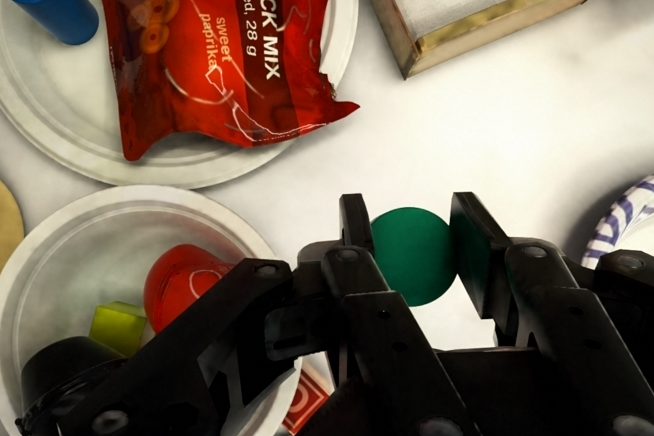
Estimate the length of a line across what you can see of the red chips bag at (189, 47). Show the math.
True span ≈ 12.4 cm
Edge pixels: (110, 61), (322, 25)
Apparent span = √((322 − 110)² + (61 − 25)²) = 215 px
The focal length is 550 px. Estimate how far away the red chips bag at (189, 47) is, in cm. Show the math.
Distance = focal length × true span / apparent span = 550 × 12.4 / 215 = 31.7 cm
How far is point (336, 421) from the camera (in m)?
0.083
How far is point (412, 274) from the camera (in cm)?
16.3
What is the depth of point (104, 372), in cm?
24.7
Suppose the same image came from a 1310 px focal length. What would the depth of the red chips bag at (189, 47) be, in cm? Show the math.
Distance = focal length × true span / apparent span = 1310 × 12.4 / 215 = 75.6 cm
